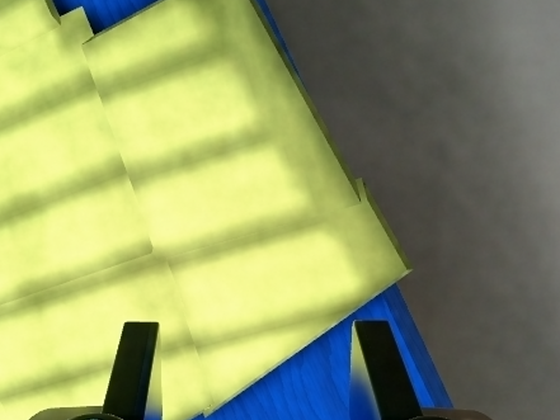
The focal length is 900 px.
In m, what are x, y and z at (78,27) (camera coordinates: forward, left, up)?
(0.254, 0.057, 0.052)

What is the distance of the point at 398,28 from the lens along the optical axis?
0.332 meters

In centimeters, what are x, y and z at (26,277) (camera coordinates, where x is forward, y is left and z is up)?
(27.5, 7.8, -2.1)

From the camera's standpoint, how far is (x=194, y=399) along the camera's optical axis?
0.269m

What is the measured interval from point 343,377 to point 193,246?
0.057 metres

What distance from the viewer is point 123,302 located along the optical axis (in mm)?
268

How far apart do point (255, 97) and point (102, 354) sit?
0.307 ft

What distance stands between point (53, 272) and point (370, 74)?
0.140 m

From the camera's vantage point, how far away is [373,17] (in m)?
0.333

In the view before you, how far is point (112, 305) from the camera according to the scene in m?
0.269

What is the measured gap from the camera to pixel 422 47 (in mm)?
331

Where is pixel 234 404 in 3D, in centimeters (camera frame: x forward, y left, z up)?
(27.1, 1.4, -5.8)

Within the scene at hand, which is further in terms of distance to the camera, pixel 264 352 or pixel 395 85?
pixel 395 85

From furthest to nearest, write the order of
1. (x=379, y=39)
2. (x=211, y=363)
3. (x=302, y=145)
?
(x=379, y=39), (x=211, y=363), (x=302, y=145)

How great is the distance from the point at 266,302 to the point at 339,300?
21 millimetres

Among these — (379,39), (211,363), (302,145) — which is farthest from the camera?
(379,39)

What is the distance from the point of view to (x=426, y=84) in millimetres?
333

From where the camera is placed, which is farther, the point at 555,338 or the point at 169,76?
the point at 555,338

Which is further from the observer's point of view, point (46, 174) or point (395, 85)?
point (395, 85)

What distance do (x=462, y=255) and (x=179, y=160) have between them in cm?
13.6

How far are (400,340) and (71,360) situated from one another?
0.101 m

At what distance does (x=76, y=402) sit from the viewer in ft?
0.919

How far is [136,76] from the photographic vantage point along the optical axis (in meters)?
0.252
